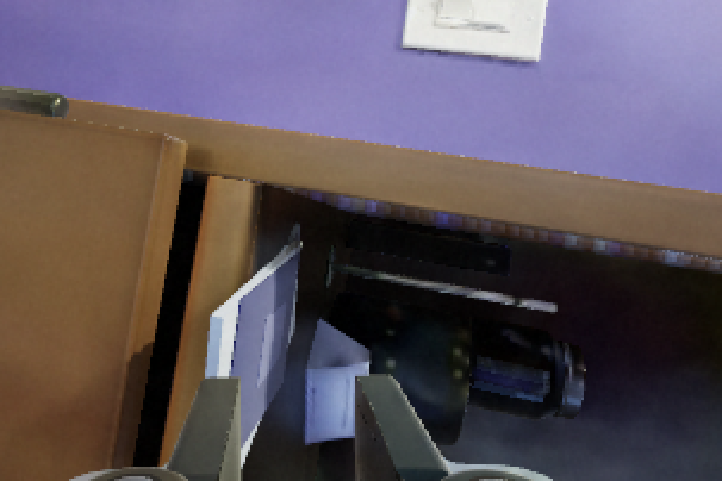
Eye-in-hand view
TCP lateral offset to the white box at [327, 420] (cm): right: 2.6
the booklet at [246, 327] left/right from fingers (cm): left: 1.2
vertical aim offset for the booklet at [246, 327], gripper frame (cm): up: 0.8
TCP lateral offset to the jar at [549, 386] (cm): right: 18.1
